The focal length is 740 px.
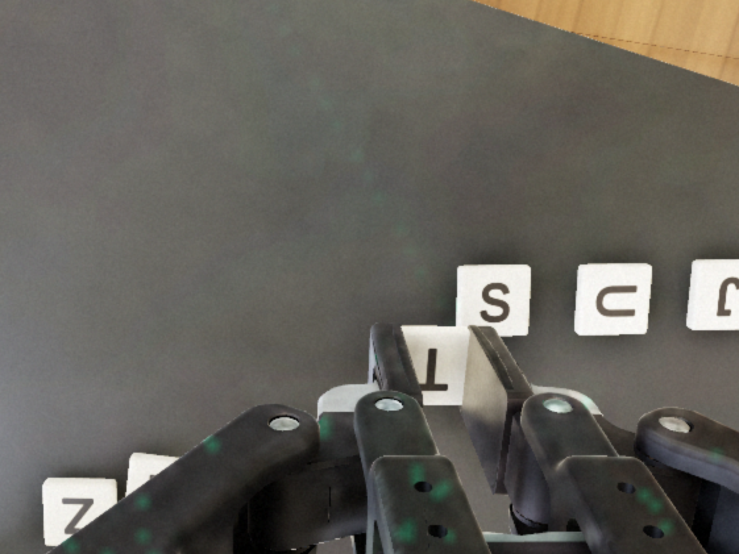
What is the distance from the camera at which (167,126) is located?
18.3 centimetres

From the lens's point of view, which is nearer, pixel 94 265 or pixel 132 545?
pixel 132 545

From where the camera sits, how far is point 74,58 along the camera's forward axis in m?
0.177

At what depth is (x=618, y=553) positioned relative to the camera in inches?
3.46

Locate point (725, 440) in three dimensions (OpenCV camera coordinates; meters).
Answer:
(0.057, 0.026, 0.121)

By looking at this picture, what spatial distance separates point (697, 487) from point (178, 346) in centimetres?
12.8

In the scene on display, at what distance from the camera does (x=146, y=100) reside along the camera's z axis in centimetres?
18.1

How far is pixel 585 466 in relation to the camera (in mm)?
104

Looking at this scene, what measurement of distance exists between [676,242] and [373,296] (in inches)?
3.24

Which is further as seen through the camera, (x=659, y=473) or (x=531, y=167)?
(x=531, y=167)

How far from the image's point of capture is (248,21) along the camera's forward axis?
0.179 meters

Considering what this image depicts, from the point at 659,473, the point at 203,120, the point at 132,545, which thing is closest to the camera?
the point at 132,545

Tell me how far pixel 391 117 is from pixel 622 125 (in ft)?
0.196

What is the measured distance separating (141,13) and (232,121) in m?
0.033

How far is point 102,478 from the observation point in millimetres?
202

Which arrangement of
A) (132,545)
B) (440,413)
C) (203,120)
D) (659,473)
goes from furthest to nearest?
(440,413) > (203,120) > (659,473) > (132,545)

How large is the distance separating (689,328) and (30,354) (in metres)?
0.178

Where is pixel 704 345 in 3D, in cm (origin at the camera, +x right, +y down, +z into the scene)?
(9.3, 1.9, 20.8)

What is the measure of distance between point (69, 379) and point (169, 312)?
33 mm

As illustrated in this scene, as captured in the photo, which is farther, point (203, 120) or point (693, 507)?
point (203, 120)

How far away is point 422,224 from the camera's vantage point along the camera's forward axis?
194 mm

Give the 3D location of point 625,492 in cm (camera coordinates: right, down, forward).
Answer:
(3.4, 2.8, 9.9)

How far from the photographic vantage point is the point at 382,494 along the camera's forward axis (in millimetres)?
96
